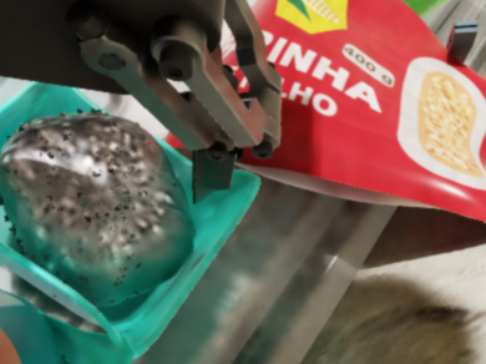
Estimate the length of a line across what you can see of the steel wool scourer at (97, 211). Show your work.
Actual size ≈ 8.1 cm
Opposite edges: (56, 115), (134, 296)
Size in pixels = √((134 - 56)² + (296 - 115)²) = 197 px
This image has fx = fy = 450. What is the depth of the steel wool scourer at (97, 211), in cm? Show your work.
Depth = focal length × actual size / size in pixels = 450 × 8.1 / 197 = 18.5 cm
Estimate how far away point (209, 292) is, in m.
0.243
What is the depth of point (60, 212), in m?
0.175
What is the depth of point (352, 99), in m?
0.204
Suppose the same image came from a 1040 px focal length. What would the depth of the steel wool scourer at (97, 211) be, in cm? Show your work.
Depth = focal length × actual size / size in pixels = 1040 × 8.1 / 197 = 42.8 cm
